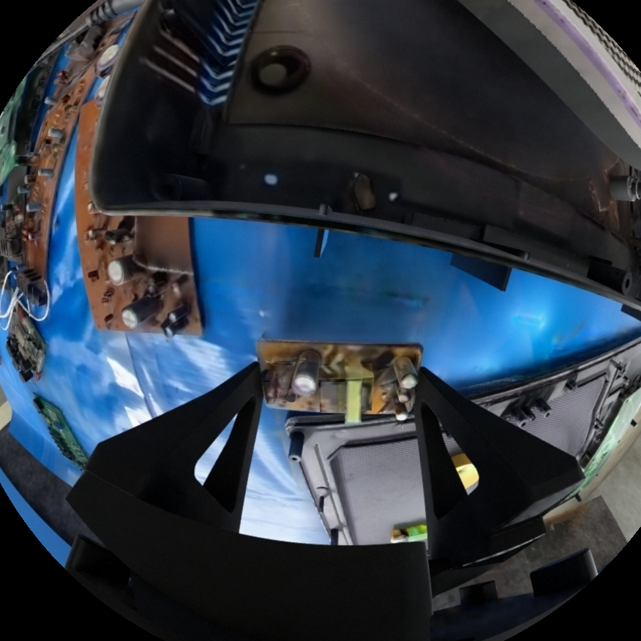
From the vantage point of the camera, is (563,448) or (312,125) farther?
(563,448)

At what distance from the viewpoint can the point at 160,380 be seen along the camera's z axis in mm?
144

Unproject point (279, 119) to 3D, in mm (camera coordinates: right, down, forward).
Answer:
(-17, -75, 78)

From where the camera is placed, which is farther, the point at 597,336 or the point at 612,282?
the point at 597,336

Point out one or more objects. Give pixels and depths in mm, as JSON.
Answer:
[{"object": "small brown circuit board", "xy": [355, 375], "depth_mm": 90}, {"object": "small green board", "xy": [68, 433], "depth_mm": 199}, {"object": "long brown circuit board", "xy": [40, 258], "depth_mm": 114}]

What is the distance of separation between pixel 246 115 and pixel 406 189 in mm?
69

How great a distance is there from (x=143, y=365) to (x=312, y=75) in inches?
7.05

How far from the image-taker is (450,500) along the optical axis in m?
0.072

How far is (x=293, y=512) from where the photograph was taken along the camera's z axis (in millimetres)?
195

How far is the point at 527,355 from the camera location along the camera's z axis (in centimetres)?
12.2

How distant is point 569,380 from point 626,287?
8.5 centimetres

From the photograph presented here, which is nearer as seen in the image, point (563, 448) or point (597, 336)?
point (597, 336)

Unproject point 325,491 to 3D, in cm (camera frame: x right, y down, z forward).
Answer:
(0.2, 12.3, 16.2)

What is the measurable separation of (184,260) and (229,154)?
5.3 cm

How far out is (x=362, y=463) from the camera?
6.00 inches

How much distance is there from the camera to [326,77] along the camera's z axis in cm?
7.0

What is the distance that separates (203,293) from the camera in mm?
119

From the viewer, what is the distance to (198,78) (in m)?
0.059
